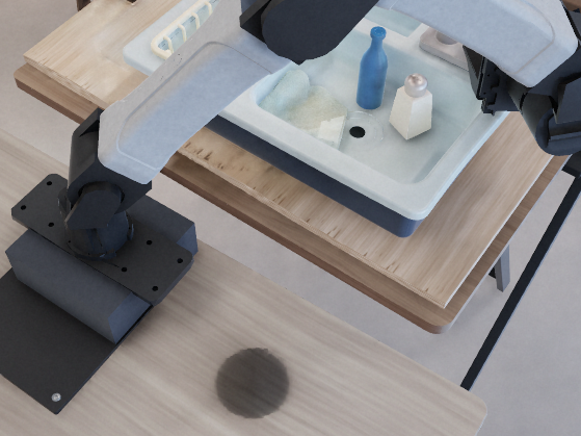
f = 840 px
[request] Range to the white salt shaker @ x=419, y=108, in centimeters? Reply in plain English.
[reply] The white salt shaker @ x=419, y=108 appears at a camera distance of 93.2 centimeters.
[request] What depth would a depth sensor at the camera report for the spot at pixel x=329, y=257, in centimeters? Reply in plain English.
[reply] The camera depth at the spot at pixel x=329, y=257 is 91.3 centimeters.
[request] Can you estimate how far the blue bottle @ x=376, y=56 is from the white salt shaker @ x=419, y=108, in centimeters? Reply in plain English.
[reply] The direct distance between the white salt shaker @ x=419, y=108 and the blue bottle @ x=376, y=56 works out to 7.4 centimeters.
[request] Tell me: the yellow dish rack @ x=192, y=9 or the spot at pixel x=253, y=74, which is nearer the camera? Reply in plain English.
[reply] Between the yellow dish rack @ x=192, y=9 and the spot at pixel x=253, y=74, the one that comes first in depth is the spot at pixel x=253, y=74.
